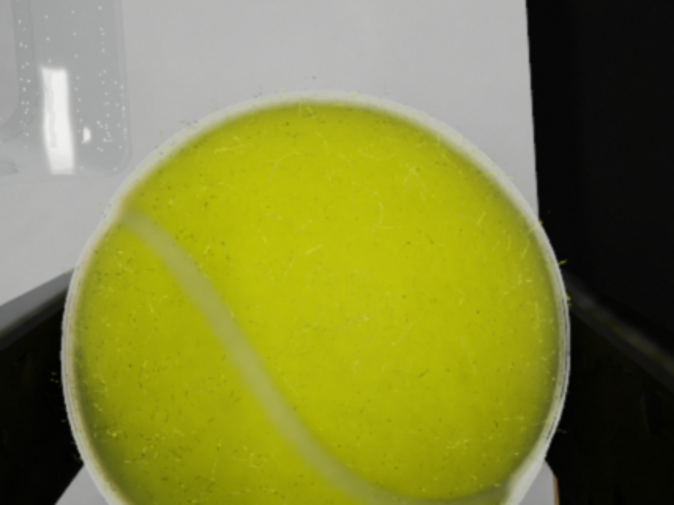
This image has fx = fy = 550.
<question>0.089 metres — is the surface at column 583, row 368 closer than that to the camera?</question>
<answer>Yes</answer>
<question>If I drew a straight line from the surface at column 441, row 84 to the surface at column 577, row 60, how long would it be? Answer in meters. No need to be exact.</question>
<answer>0.24</answer>
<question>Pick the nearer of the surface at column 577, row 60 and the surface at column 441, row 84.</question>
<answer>surface at column 441, row 84</answer>
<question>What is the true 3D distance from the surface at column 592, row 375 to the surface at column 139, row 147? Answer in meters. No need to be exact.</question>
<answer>0.17</answer>
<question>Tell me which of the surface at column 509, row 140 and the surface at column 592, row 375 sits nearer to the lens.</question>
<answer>surface at column 592, row 375</answer>
